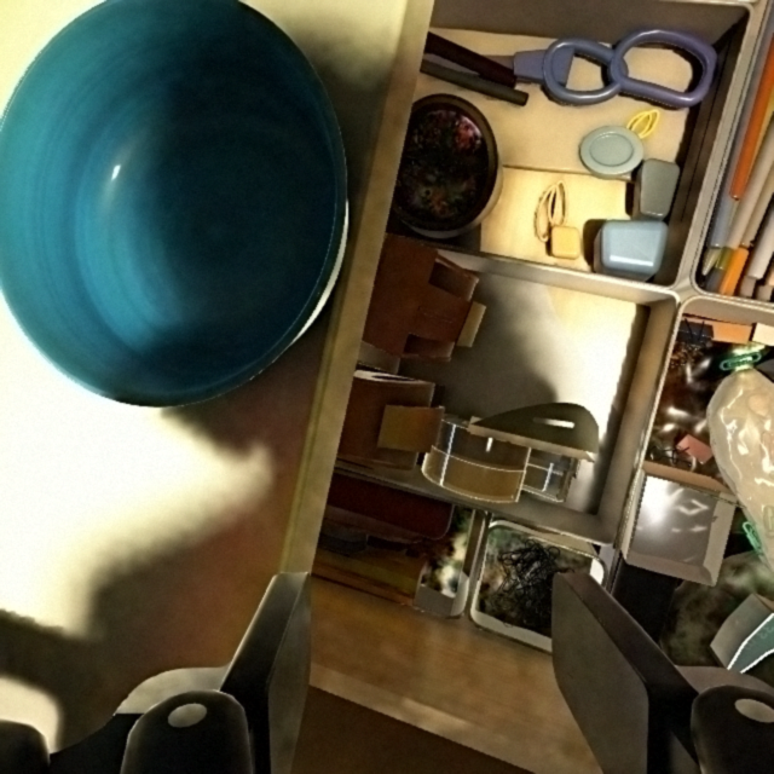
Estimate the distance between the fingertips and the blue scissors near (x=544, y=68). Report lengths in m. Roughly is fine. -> My estimate: 0.34 metres.
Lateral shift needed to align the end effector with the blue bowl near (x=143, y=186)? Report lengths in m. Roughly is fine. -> Roughly 0.10 metres to the left.
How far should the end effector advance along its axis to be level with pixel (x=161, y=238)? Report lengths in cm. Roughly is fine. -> Approx. 9 centimetres.
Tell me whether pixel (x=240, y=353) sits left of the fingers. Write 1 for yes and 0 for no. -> 1
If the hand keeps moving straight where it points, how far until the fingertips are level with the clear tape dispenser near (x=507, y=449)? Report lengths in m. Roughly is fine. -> Approx. 0.21 metres.
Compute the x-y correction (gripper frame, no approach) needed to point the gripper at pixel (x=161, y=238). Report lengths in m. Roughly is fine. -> It's 0.09 metres to the left and 0.09 metres up.
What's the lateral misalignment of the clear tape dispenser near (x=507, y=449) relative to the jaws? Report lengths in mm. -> Best guess: 63 millimetres to the right.
